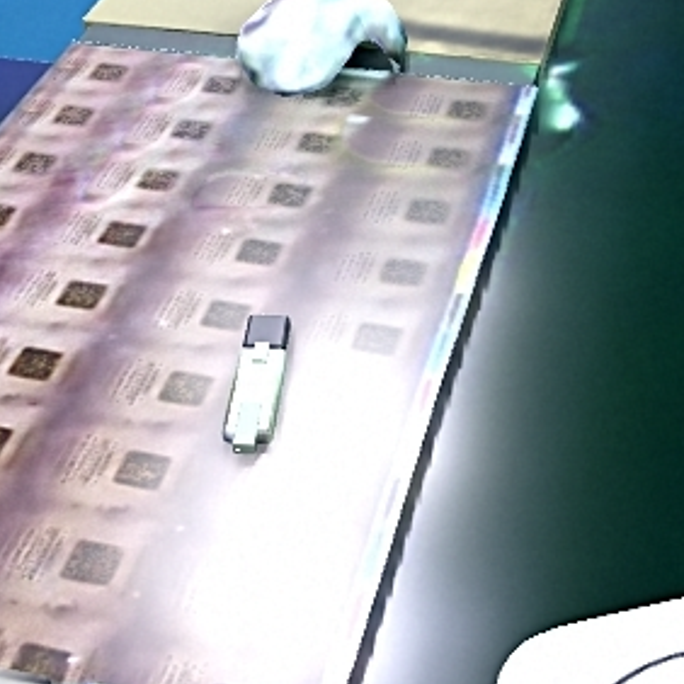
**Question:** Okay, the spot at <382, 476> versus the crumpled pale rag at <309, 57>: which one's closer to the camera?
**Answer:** the spot at <382, 476>

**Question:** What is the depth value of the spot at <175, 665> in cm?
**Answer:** around 54.7 centimetres

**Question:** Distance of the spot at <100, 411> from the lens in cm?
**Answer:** around 68.4 centimetres

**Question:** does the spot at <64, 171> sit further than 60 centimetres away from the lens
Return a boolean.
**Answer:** true

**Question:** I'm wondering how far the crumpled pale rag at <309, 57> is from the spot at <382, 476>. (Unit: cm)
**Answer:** around 42.1 centimetres

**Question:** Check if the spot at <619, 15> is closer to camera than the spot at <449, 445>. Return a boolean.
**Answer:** false

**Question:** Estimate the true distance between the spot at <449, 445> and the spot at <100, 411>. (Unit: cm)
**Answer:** around 19.3 centimetres

